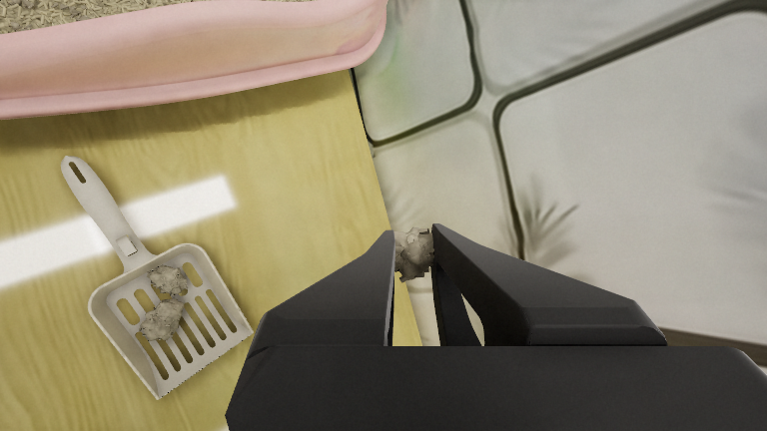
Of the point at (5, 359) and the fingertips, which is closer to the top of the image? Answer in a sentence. The fingertips are nearer the top of the image than the point at (5, 359).
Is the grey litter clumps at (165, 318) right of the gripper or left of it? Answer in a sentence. The lateral correction needed for the grey litter clumps at (165, 318) is to the left.
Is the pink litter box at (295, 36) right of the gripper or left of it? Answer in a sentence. The lateral correction needed for the pink litter box is to the left.
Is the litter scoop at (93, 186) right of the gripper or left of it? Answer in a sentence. The lateral correction needed for the litter scoop is to the left.
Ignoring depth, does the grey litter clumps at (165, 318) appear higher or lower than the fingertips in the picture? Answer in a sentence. The grey litter clumps at (165, 318) is lower in the picture.
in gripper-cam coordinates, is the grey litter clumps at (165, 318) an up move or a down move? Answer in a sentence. For the fingers to point right at the grey litter clumps at (165, 318), the wrist-cam view says move down.
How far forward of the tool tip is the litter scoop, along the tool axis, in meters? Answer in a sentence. Looking down the gripper's axis, the fingertips are behind the litter scoop by 0.186 m.
